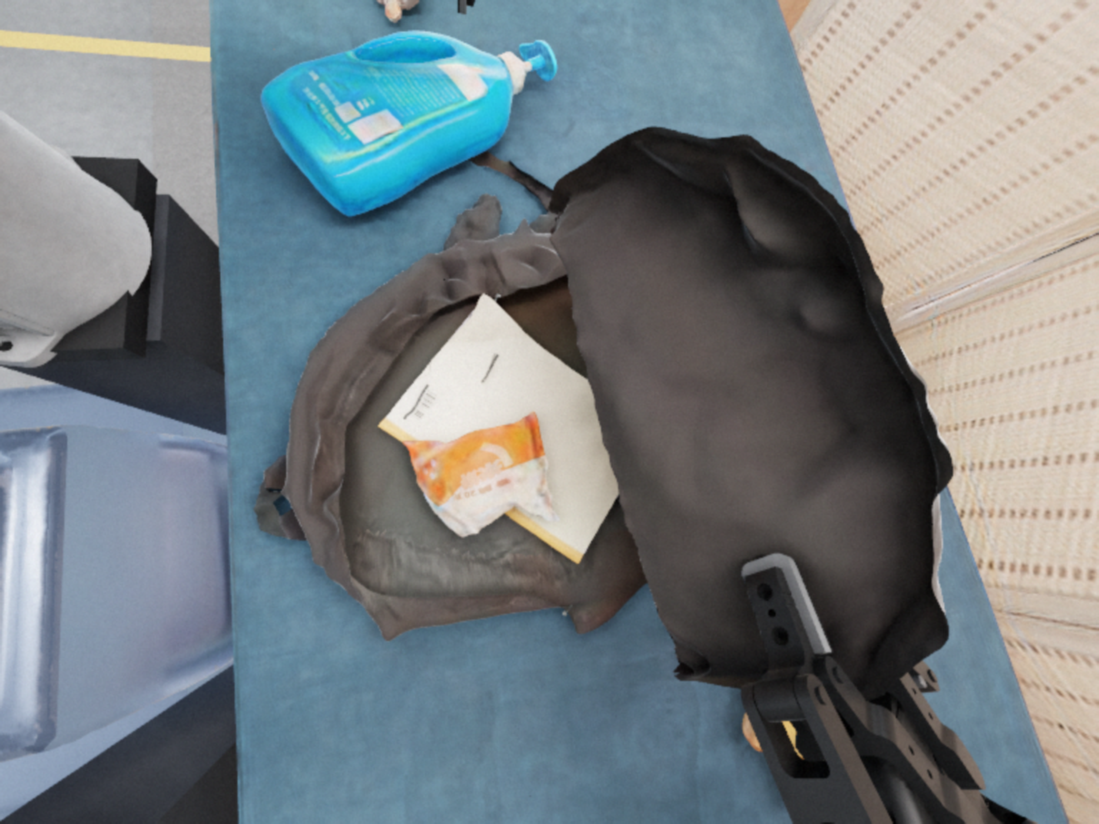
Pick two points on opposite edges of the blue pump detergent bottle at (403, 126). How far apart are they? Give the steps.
Real size ≈ 13.4 cm
Endpoints: (359, 45), (430, 175)
Size in pixels = √((430 - 359)² + (175 - 45)²) = 148 px
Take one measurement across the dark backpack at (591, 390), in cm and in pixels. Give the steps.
Real size ≈ 39.4 cm
Endpoints: (310, 352), (942, 439)
Size in pixels = √((942 - 310)² + (439 - 352)²) = 638 px
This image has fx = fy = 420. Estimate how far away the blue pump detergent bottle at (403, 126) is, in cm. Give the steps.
Depth = focal length × real size / size in pixels = 420 × 13.4 / 148 = 38.0 cm
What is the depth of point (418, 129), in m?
0.38
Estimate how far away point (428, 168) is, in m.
0.40
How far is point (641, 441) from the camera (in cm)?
22.4
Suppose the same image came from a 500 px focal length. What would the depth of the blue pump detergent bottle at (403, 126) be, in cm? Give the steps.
Depth = focal length × real size / size in pixels = 500 × 13.4 / 148 = 45.3 cm
